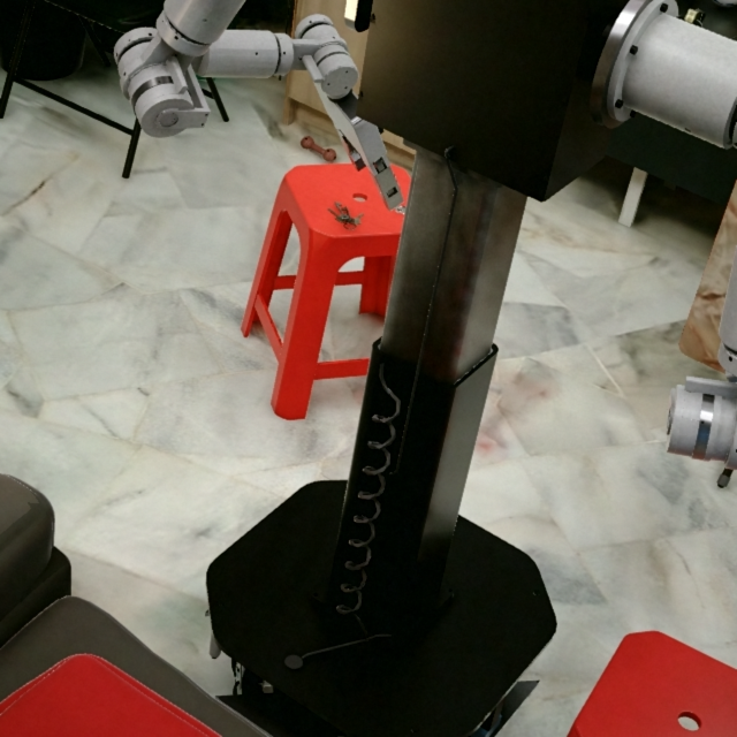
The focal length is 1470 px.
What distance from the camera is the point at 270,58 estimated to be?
2.309 meters

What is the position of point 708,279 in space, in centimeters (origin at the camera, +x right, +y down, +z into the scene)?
(70.5, -18.5, 304.8)

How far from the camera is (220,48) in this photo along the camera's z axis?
7.429 ft

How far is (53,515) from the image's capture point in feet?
6.938

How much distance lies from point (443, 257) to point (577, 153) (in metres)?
0.238

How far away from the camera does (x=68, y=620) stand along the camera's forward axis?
2.089 metres

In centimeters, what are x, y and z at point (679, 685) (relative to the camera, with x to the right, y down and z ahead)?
(45.0, 45.9, 212.7)

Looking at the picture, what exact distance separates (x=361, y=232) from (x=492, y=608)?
882mm

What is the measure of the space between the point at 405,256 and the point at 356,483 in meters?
0.414

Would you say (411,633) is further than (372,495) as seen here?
Yes

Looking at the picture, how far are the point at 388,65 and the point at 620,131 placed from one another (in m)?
2.061

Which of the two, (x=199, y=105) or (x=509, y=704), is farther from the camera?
(x=509, y=704)

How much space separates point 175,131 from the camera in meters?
2.207

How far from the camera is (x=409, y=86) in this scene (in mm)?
1825

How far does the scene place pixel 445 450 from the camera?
2.124 meters

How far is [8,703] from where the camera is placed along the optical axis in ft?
6.078

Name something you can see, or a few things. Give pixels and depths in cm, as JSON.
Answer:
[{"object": "red plastic stool", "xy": [295, 202], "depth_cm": 303.7}]

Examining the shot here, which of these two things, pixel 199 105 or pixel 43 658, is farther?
pixel 199 105
